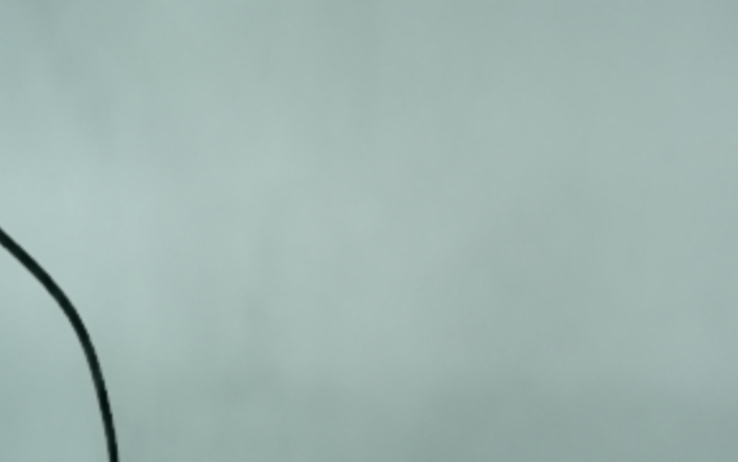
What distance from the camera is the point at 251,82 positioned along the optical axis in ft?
1.119

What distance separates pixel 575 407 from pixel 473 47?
124 millimetres

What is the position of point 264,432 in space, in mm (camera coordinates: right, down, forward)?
(-42, 82, 343)

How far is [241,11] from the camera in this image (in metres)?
0.343

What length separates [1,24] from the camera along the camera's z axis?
420 millimetres

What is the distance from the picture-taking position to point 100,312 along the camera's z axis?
0.391m

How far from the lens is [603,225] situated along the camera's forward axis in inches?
10.61

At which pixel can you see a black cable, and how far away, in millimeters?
[49, 282], 299 millimeters

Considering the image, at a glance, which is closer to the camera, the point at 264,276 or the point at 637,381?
the point at 637,381

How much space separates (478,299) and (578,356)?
3.9 centimetres

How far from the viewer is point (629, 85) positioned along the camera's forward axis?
0.868ft

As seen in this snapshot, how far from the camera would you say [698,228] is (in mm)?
255

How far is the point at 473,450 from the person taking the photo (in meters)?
0.295

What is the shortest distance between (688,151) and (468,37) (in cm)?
8.2

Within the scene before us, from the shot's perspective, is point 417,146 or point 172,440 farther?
point 172,440

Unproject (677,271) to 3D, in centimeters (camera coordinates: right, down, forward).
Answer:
(9.3, 1.2, 25.8)

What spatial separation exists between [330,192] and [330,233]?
0.60 inches

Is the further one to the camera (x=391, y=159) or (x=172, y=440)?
(x=172, y=440)
